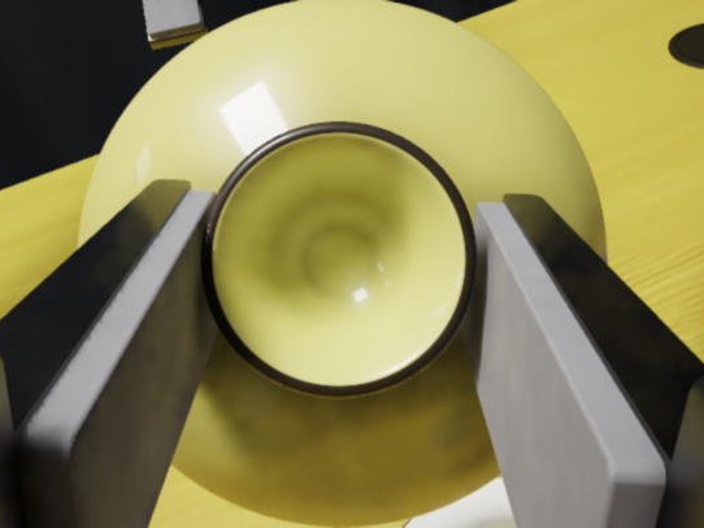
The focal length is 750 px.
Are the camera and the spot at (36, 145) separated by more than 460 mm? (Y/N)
Y
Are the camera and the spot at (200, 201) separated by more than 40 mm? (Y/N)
Y
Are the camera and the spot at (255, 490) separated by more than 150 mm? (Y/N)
N
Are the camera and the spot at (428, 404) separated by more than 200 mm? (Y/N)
N
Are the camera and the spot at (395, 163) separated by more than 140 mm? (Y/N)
N
